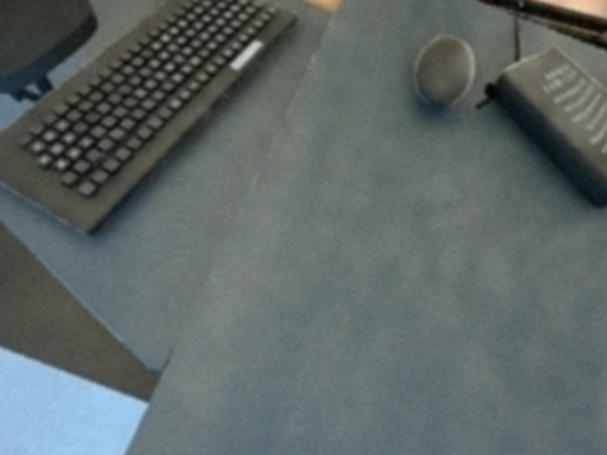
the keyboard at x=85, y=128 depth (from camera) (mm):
472
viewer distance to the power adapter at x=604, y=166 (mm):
370
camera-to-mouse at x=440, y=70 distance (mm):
418
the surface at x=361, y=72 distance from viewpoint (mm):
462
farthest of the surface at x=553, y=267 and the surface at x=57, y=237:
surface at x=57, y=237
